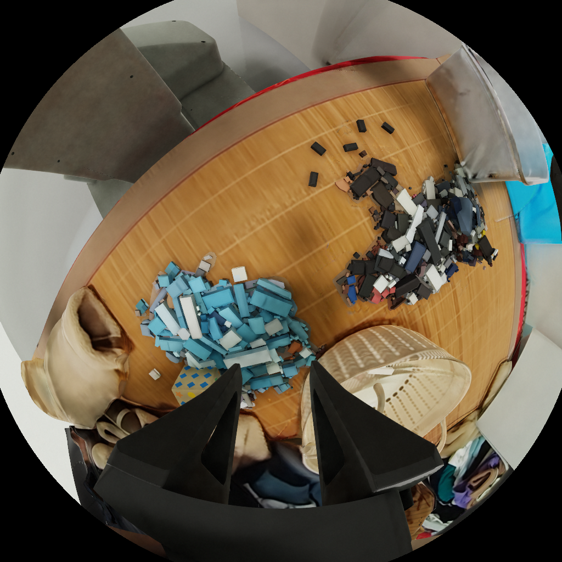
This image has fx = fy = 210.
Gripper needs to face the plastic container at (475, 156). What's the shift across and up/down?
[a] left 283mm, up 192mm
[b] right 283mm, up 192mm
[c] right 283mm, down 192mm
[d] left 283mm, down 192mm
b
What lateral offset separates the beige cloth at (89, 335) from the gripper's fingertips?
[a] left 257mm
[b] right 257mm
a
How far must the arm move sideways so the gripper is aligned with the spot at (438, 348)?
[a] left 177mm
[b] right 177mm
b
Alignment to the spot at (254, 464), two components please: lateral and vertical.
[a] right 42mm, up 309mm
[b] left 42mm, down 309mm
[c] left 42mm, up 309mm
[d] right 42mm, down 309mm
b
Would a move to the left bring the gripper in line with the spot at (379, 288)?
[a] Yes
[b] No
b
How far past the fingertips, in the pointing direction, is the spot at (438, 348)?
[a] 58mm
[b] 30mm
[c] 15mm
[d] 111mm
a
